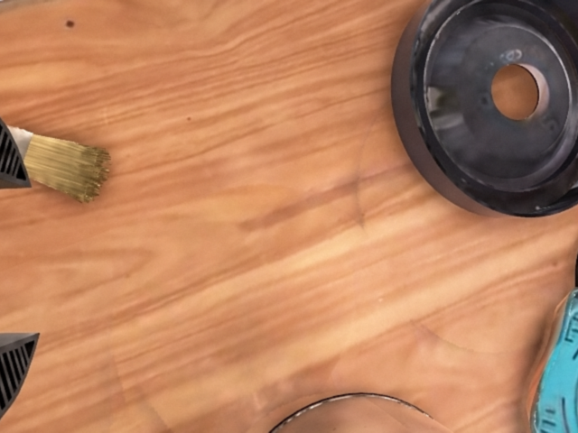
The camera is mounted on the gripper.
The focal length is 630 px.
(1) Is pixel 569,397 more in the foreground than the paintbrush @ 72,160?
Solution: No
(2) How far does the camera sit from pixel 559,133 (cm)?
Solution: Around 39.4 cm
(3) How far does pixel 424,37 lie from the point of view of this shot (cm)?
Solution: Around 37.9 cm
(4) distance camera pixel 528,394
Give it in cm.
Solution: Around 38.9 cm
